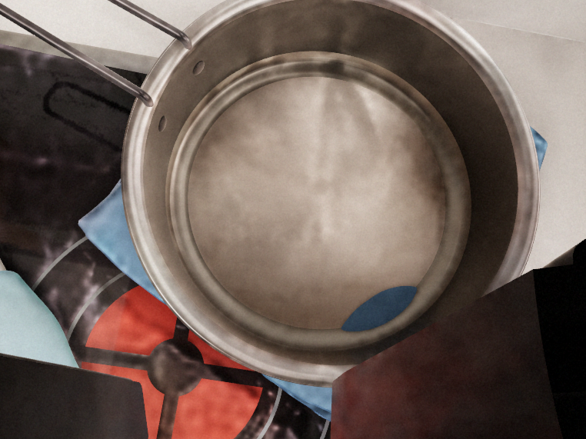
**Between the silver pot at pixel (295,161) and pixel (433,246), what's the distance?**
The vector from the silver pot at pixel (295,161) to pixel (433,246) has a length of 1.9 inches.

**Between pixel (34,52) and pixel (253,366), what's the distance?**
The vector from pixel (34,52) to pixel (253,366) has a length of 4.7 inches.

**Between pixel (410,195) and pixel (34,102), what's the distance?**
The vector from pixel (410,195) to pixel (34,102) has a length of 4.6 inches.

